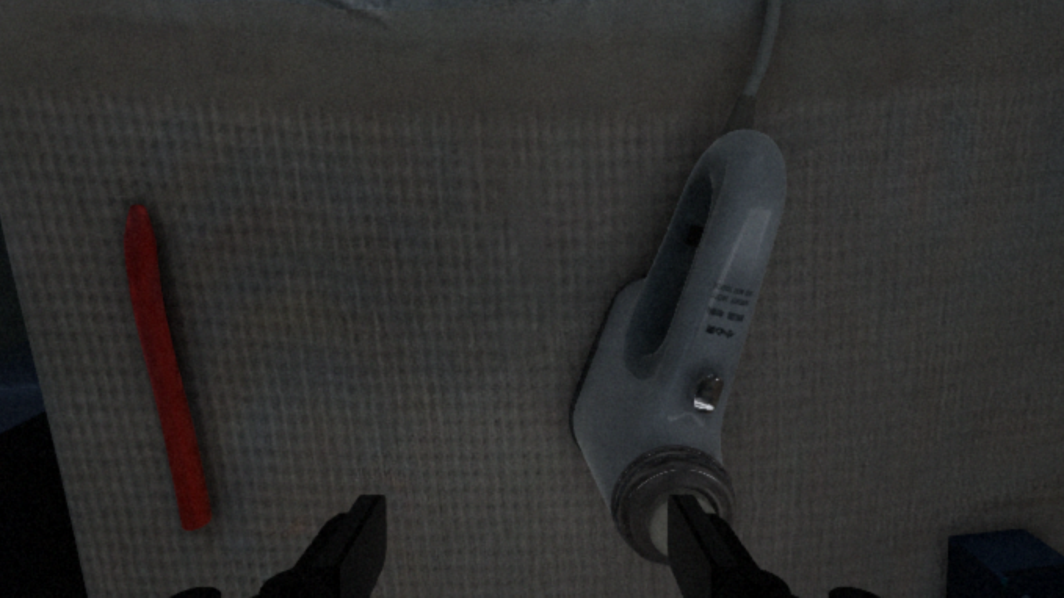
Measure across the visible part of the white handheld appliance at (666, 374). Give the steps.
Actual span ≈ 19.1 cm
Opposite edges: (638, 555), (700, 158)
Apparent span = √((700 - 638)² + (555 - 158)²) = 402 px
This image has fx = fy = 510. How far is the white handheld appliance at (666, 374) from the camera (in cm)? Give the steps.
Depth = focal length · actual span / apparent span = 510 · 19.1 / 402 = 24.2 cm
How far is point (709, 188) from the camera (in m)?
0.258
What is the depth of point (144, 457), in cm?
32.2
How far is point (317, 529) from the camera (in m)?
0.332
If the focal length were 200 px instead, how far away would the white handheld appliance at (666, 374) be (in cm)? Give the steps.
Depth = focal length · actual span / apparent span = 200 · 19.1 / 402 = 9.5 cm
